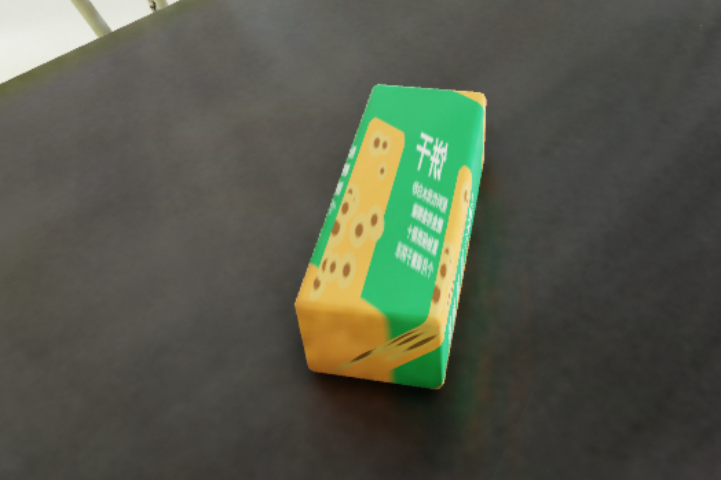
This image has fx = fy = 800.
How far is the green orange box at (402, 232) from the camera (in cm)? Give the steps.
True span: about 6.0 cm
Opposite edges: (324, 219), (469, 244)
Apparent span = sqrt((469 - 324)^2 + (244 - 219)^2) = 147 px
Depth = focal length * true span / apparent span = 800 * 6.0 / 147 = 32.7 cm
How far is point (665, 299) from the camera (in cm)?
31.9
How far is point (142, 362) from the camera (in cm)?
31.0
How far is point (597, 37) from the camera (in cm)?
45.2
